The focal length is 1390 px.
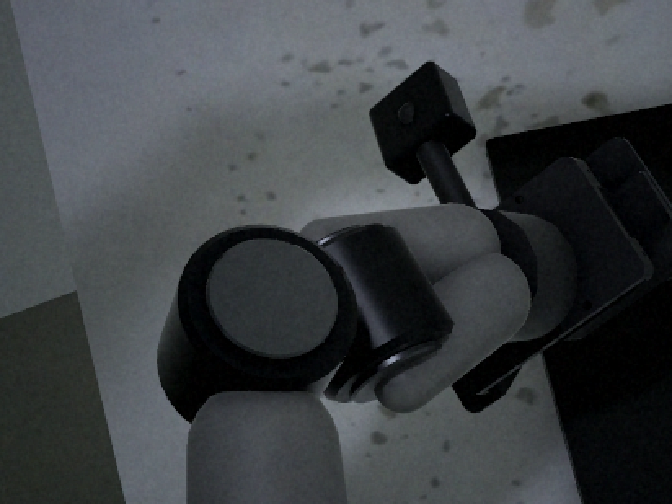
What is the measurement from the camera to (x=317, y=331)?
47.3 cm

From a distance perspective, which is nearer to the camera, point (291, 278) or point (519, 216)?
point (291, 278)

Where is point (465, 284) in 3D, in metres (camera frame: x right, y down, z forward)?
(0.051, 0.013, 0.550)

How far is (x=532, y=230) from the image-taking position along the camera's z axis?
22.77 inches

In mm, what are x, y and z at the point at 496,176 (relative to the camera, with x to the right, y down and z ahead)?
(91, -43, 785)

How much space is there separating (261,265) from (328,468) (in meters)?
0.074

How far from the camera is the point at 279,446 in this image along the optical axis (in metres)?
0.455

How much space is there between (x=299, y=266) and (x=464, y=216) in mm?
105

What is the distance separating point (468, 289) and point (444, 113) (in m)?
0.105

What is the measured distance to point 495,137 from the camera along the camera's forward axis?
80.1 centimetres

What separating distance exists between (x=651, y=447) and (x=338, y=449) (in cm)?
25.9

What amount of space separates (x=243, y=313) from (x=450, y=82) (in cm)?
21.9

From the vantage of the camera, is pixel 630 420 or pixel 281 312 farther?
pixel 630 420

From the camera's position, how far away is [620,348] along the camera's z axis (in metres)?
0.713

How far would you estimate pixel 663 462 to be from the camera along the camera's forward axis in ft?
2.211

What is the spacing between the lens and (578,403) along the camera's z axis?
2.289ft

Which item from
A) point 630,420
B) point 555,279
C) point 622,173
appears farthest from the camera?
point 630,420

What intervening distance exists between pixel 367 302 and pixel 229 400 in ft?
0.251

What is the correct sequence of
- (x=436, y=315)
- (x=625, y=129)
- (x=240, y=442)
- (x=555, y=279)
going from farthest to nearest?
1. (x=625, y=129)
2. (x=555, y=279)
3. (x=436, y=315)
4. (x=240, y=442)

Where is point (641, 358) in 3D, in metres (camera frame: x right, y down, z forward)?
(0.156, 0.054, 0.708)

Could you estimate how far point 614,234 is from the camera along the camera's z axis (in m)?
0.597

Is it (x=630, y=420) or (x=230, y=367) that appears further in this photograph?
(x=630, y=420)

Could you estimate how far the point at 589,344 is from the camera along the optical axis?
28.19 inches
